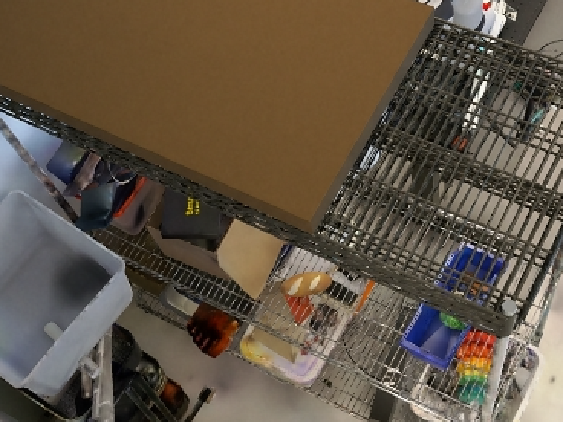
The estimated depth of the blue plastic bin near (424, 335) from the camera is 2.55 m.
Of the brown bread loaf near (299, 286) and the point at (546, 246), the shallower in depth is the brown bread loaf near (299, 286).
The distance between the lens and the translucent plastic tub near (2, 300) is 2.65 m.
When the point at (540, 404) and the flat carton near (328, 55) are compared by camera distance, the farther is the point at (540, 404).
